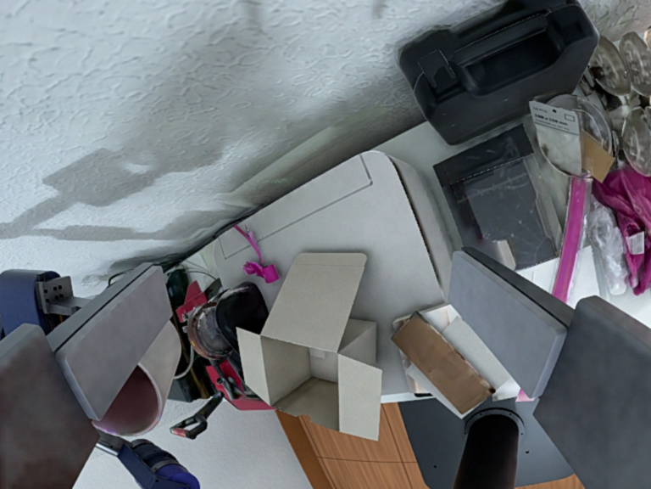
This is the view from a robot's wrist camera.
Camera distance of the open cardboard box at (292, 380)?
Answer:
About 41 centimetres.
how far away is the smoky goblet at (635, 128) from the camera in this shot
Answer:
About 22 centimetres.
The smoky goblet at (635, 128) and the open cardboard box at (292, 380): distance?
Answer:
About 60 centimetres.
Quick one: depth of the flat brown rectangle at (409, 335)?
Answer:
About 33 centimetres.
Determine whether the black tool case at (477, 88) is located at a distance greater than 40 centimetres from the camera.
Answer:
No.
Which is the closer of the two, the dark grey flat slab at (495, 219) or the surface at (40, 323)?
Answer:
The surface at (40, 323).
